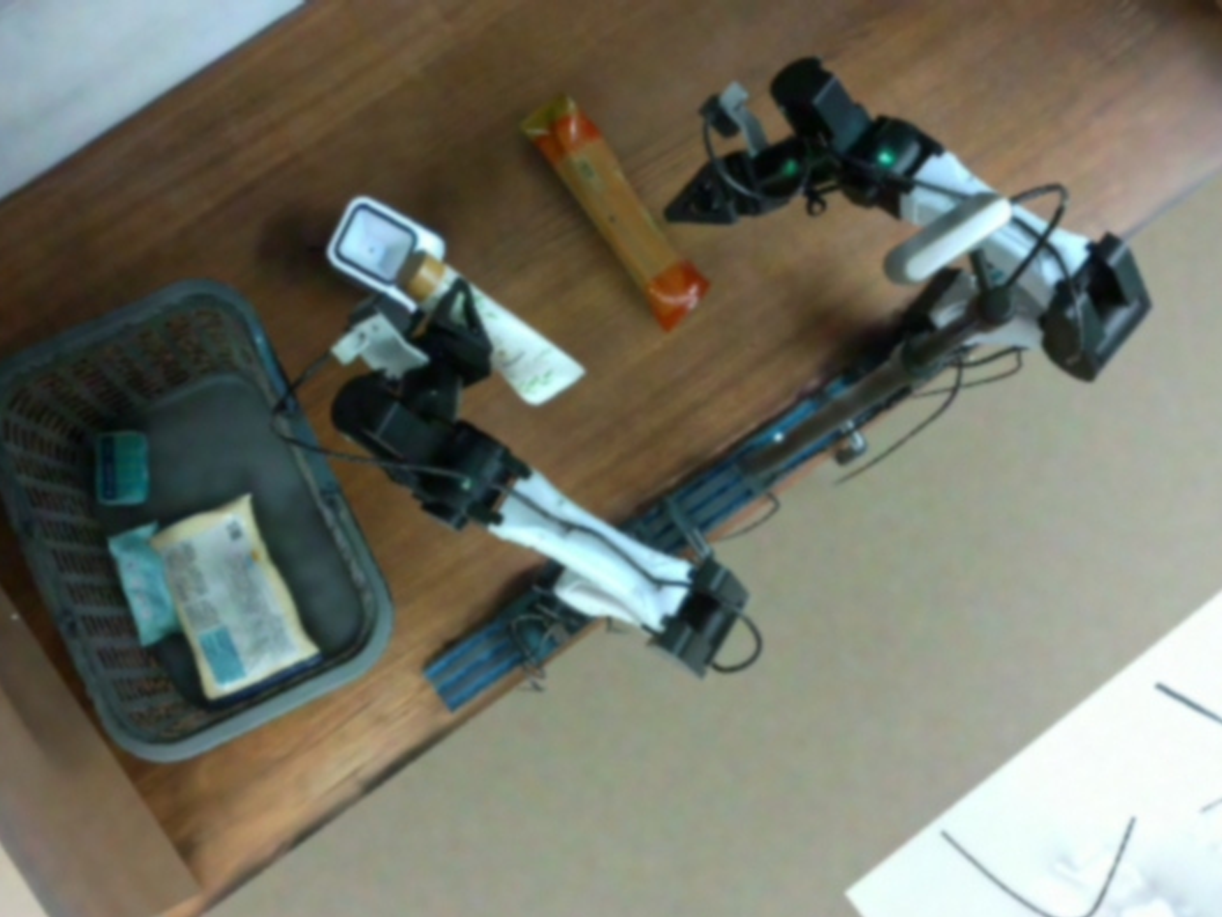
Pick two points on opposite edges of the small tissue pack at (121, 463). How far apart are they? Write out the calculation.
Actual size ≈ 8.2 cm
Opposite edges: (121, 430), (121, 504)
Apparent size = 504 - 430 = 74 px
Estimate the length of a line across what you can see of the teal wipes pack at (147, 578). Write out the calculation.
Actual size ≈ 12.1 cm
Opposite edges: (131, 530), (166, 634)
Apparent size = √((166 - 131)² + (634 - 530)²) = 110 px
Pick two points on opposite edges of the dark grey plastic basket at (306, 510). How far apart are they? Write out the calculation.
Actual size ≈ 43.4 cm
Opposite edges: (85, 322), (275, 717)
Apparent size = √((275 - 85)² + (717 - 322)²) = 438 px
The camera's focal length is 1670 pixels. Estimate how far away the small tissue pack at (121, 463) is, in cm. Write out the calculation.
Distance = focal length · actual size / apparent size = 1670 · 8.2 / 74 = 185.1 cm
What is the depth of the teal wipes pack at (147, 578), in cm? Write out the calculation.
Distance = focal length · actual size / apparent size = 1670 · 12.1 / 110 = 183.7 cm
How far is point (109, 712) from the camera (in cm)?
161.1
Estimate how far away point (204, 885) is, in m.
1.86
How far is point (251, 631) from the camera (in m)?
1.84
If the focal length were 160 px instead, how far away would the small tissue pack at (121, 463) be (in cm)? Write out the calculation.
Distance = focal length · actual size / apparent size = 160 · 8.2 / 74 = 17.7 cm
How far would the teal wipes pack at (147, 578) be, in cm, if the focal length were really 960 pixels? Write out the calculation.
Distance = focal length · actual size / apparent size = 960 · 12.1 / 110 = 105.6 cm
